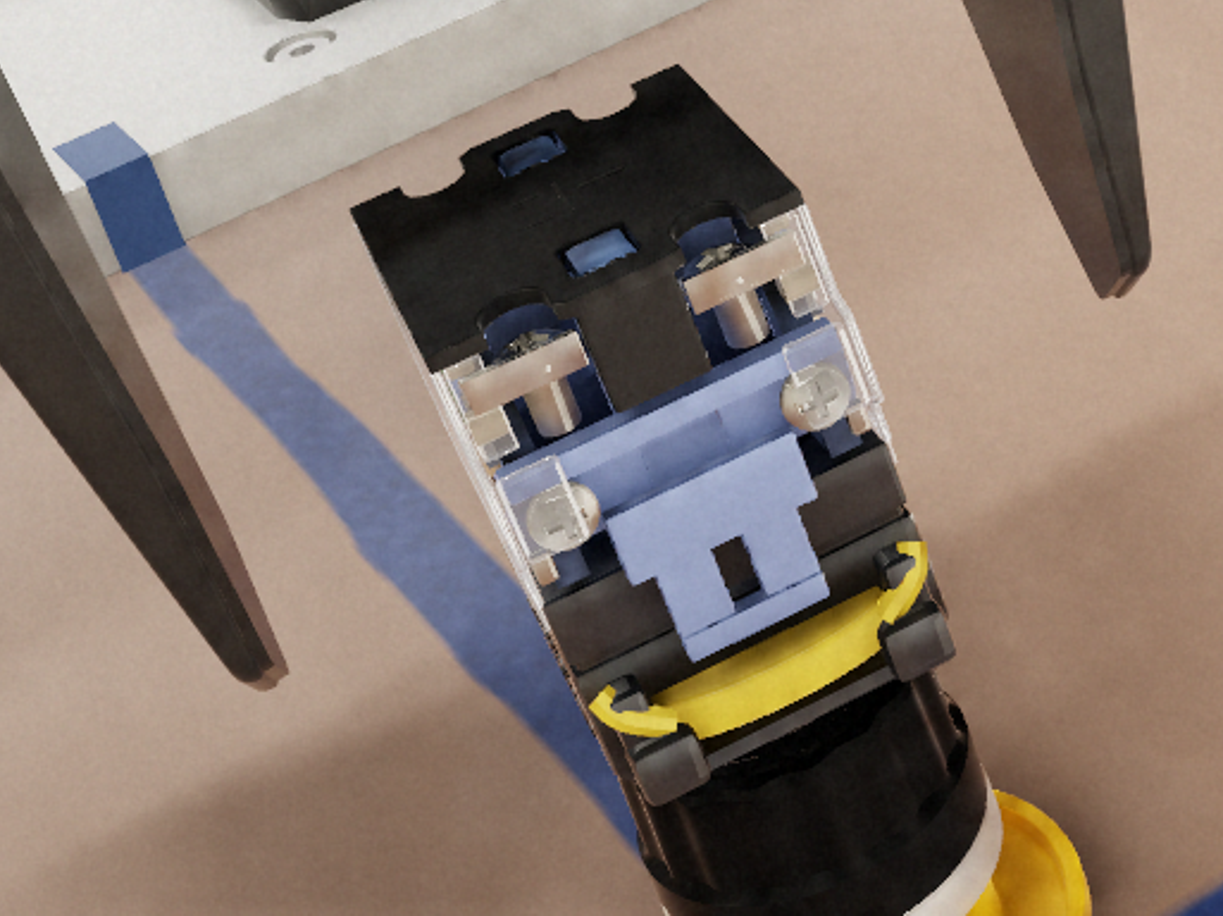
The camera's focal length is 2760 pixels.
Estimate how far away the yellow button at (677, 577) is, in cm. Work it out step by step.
Real size: about 2.8 cm
Opposite edges: (544, 636), (898, 479)
Size in the image = sqrt((898 - 544)^2 + (636 - 479)^2) = 387 px
Depth = focal length * real size / size in the image = 2760 * 2.8 / 387 = 20.0 cm
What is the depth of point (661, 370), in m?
0.191
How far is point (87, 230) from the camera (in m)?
0.406
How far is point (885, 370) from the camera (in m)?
0.332
